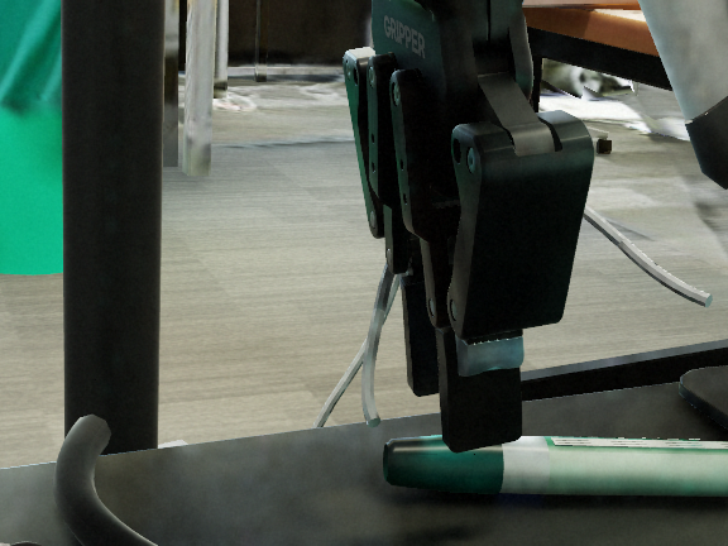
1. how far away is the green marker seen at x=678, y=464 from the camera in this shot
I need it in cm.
Roughly 37.2 centimeters.
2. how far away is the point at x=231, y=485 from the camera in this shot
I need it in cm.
Roughly 37.0 centimeters.
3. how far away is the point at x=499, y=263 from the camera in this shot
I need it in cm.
Roughly 28.8 centimeters.
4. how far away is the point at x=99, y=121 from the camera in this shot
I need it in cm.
Roughly 40.0 centimeters.
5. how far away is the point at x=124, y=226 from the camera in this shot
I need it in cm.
Roughly 41.2 centimeters.
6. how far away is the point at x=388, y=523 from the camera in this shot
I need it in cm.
Roughly 35.5 centimeters.
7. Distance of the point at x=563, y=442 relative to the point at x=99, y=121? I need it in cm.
Roughly 18.0 centimeters.
